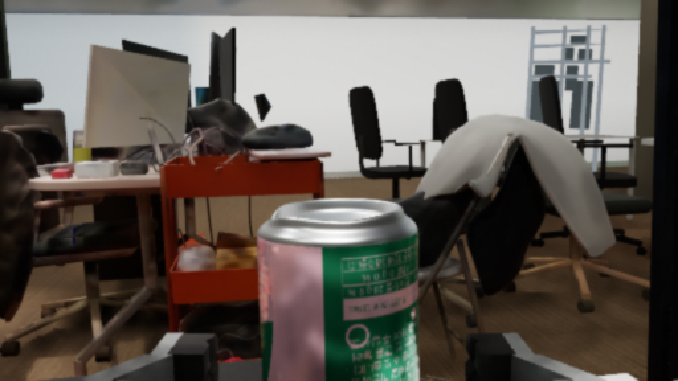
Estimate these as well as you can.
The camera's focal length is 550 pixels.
Robot self-check: advance 11 inches in gripper direction; still short of the spot at column 654, row 173? (Y/N)
Answer: N
How far sideways must you move the gripper to be aligned with the spot at column 668, row 8? Roughly is fine. Reply in plain English.
Answer: To line the gripper up with the spot at column 668, row 8, it needs to move 8 inches right.
Whether the spot at column 654, row 173 is to the gripper's right. (Y/N)
Answer: Y
How far are the gripper fingertips from the spot at column 654, row 332? Roughly is fine. Reply in plain English.
Answer: The gap from the gripper tips to the spot at column 654, row 332 is around 12 inches.
Would moving the gripper 4 inches in its pointing direction leave it still before the spot at column 668, row 8? (Y/N)
Answer: Y
